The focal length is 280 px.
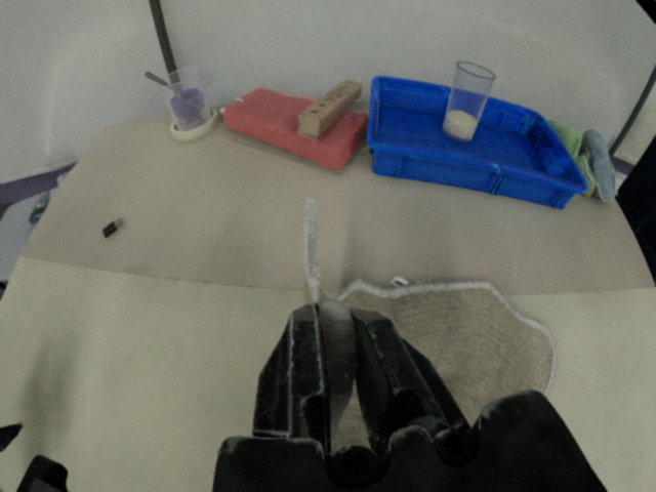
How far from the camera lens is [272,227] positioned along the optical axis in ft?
1.103

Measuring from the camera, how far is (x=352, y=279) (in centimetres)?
29.6

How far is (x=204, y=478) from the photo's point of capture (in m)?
0.179

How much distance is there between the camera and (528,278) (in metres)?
0.290

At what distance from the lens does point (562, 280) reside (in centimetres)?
28.5

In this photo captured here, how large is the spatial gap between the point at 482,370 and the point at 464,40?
629 mm

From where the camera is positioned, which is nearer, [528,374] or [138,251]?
[528,374]

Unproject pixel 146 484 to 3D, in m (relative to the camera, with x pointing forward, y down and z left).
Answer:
(0.165, 0.231, 0.177)

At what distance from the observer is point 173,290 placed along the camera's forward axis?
288 millimetres

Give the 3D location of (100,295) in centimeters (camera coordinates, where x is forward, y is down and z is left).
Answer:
(28.0, 6.4, 29.2)

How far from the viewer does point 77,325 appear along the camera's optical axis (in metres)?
0.255

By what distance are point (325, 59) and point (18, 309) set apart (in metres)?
0.758

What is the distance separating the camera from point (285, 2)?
40.9cm

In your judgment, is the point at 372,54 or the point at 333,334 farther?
the point at 372,54

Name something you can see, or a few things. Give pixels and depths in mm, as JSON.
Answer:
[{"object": "red flat block", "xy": [277, 120], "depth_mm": 401}, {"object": "clear tall cylinder", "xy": [459, 121], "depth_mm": 409}, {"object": "blue plastic bin", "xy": [403, 120], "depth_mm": 471}, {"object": "tan wooden block", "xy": [350, 89], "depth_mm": 401}, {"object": "clear plastic jug", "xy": [179, 101], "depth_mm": 396}]

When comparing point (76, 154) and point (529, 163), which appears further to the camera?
point (76, 154)

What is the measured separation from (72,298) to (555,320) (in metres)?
0.626

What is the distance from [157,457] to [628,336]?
0.603m
